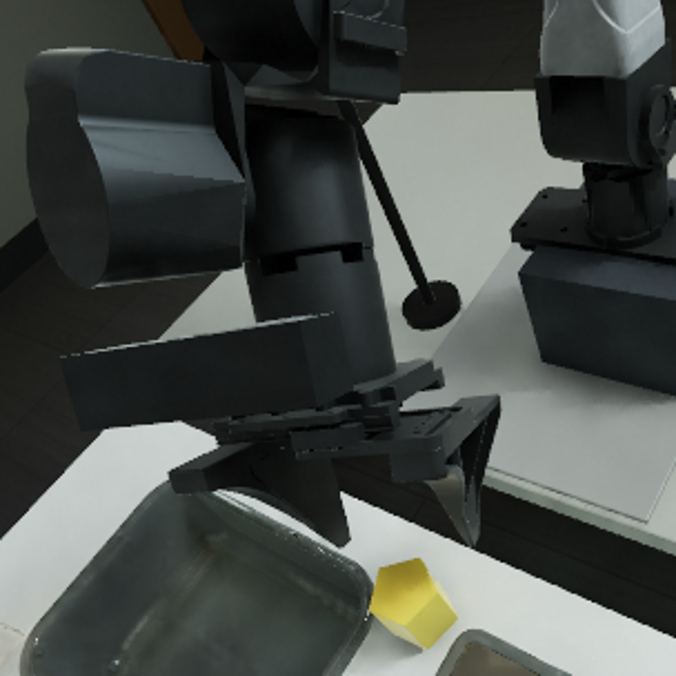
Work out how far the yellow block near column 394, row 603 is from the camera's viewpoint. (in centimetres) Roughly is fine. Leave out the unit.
33
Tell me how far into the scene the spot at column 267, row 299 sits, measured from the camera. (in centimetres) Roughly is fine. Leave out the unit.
27
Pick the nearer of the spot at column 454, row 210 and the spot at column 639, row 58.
spot at column 639, row 58
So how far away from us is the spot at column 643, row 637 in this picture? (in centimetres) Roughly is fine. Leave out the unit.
29
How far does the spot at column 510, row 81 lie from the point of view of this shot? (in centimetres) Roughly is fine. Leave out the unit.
202
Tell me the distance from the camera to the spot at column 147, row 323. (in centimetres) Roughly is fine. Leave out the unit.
189
